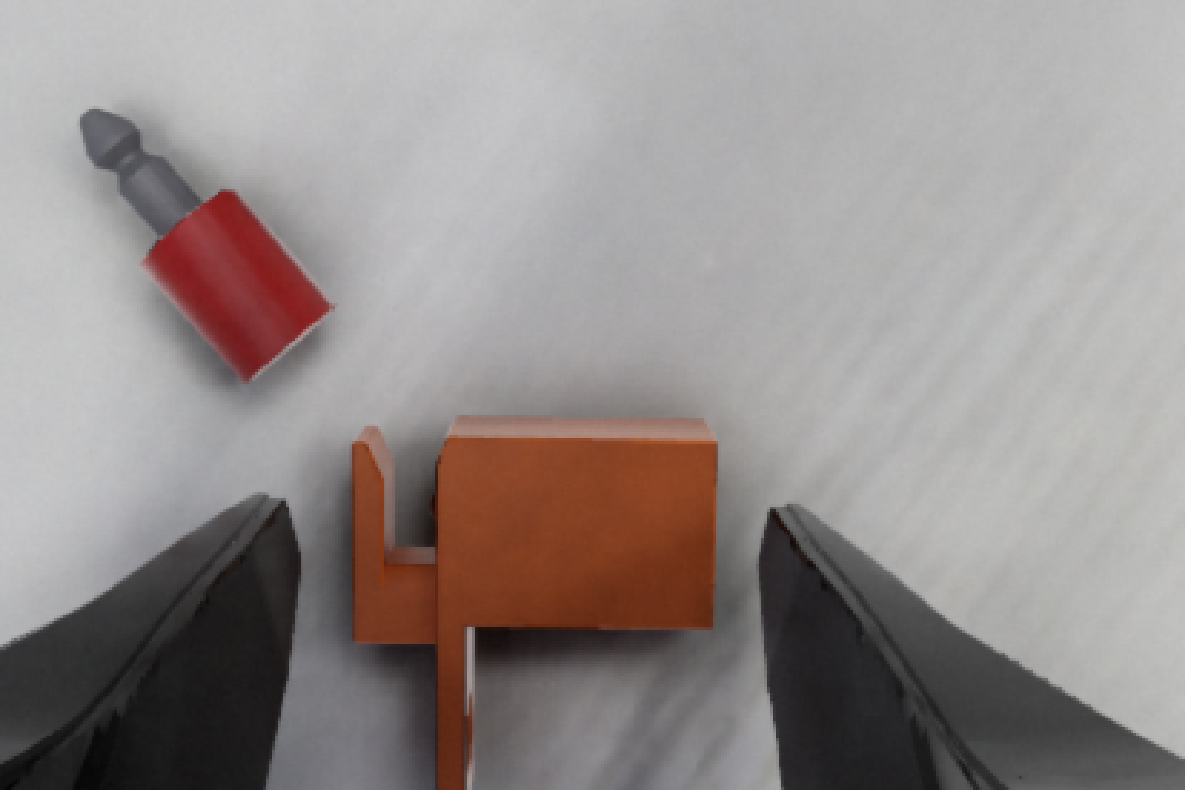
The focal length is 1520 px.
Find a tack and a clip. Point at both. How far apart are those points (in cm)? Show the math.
Tack: pixel (250, 287), depth ~ 15.3 cm
Clip: pixel (622, 510), depth ~ 15.5 cm
Difference in the image plane ~ 4.4 cm
Depth difference = 15.5 - 15.3 = 0.2 cm
Total distance = sqrt(difference in the image plane**2 + depth difference**2) = sqrt(4.4**2 + 0.2**2) = 4.4 cm
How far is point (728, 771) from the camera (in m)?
0.175
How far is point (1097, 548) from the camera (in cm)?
17.1
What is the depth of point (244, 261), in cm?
15.4
